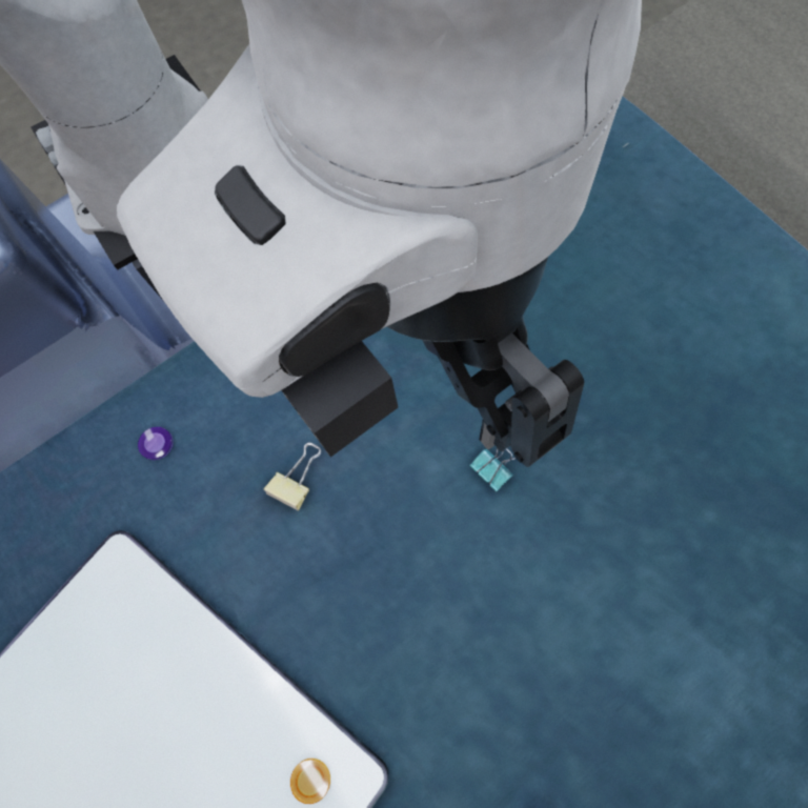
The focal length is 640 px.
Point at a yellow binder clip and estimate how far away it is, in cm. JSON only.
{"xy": [278, 487], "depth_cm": 53.8}
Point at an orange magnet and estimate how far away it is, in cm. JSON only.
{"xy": [312, 773], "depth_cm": 46.8}
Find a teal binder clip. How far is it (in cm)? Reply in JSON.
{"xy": [488, 469], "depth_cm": 54.1}
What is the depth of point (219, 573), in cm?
52.7
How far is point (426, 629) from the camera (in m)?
0.51
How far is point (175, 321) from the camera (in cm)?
99.6
